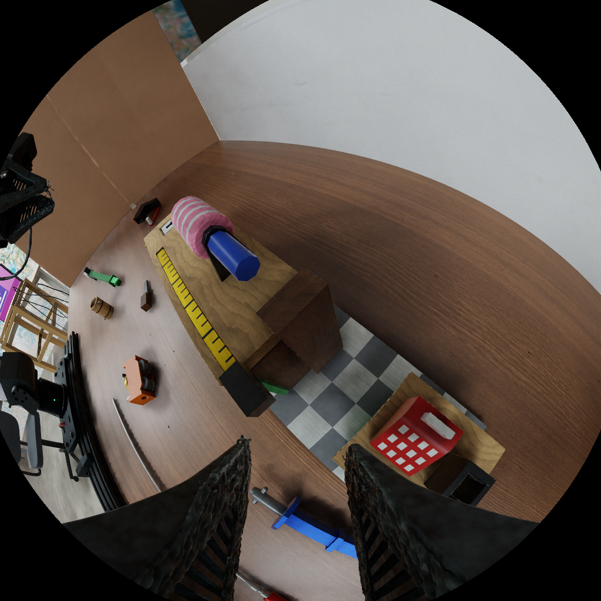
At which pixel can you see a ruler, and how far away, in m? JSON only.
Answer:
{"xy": [243, 376], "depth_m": 0.103}

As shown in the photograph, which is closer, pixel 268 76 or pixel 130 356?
pixel 130 356

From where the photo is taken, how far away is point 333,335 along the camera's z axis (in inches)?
6.51

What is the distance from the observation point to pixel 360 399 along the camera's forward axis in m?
0.18

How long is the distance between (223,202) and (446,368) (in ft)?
1.50

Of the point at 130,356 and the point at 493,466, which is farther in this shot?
the point at 130,356

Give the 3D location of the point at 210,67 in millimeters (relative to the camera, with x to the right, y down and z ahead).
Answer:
(-251, -655, 349)

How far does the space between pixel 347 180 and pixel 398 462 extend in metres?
0.39

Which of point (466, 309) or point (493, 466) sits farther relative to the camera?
point (466, 309)

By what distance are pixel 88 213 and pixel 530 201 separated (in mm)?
1103

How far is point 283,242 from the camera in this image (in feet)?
1.01

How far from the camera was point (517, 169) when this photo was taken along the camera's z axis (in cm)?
17.0

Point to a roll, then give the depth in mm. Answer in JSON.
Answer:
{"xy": [196, 215], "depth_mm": 121}

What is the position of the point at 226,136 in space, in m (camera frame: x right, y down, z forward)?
(-0.267, -0.591, 0.631)

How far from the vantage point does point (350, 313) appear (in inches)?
9.26

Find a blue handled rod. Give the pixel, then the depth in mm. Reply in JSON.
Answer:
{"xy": [245, 269], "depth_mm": 107}

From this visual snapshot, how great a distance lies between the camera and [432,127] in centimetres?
23.0

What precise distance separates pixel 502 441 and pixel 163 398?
1.294 feet

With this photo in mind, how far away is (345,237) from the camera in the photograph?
0.28m

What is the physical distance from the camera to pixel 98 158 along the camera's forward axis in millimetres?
408
